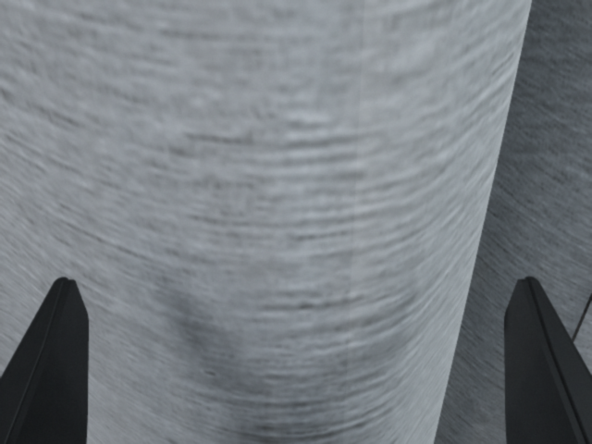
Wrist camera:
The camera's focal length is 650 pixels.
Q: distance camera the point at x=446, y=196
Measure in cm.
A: 12.5
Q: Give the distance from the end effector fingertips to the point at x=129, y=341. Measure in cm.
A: 5.4
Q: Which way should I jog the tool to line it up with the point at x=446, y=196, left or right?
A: right
